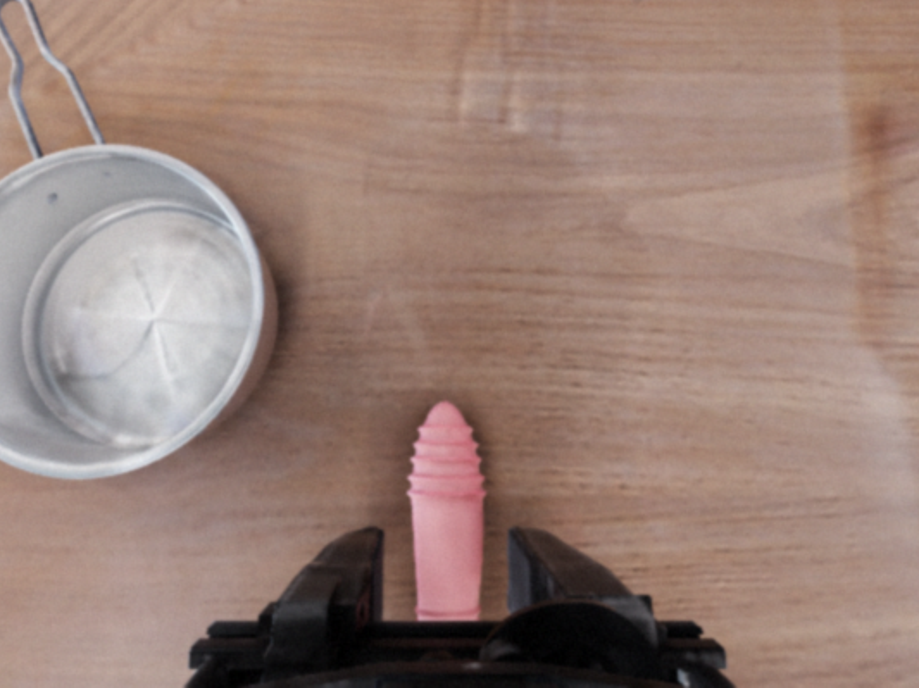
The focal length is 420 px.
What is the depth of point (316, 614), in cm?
7.8
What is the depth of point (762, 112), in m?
0.159
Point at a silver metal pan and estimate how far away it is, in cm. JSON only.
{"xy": [81, 316], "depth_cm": 15.1}
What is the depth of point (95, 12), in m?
0.167
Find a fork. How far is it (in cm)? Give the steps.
Position in the image: (450, 569)
Edge pixels: (412, 511), (482, 511)
Apparent size = 482 - 412 = 70 px
Actual size ≈ 2.2 cm
Distance = focal length × actual size / apparent size = 420 × 2.2 / 70 = 13.2 cm
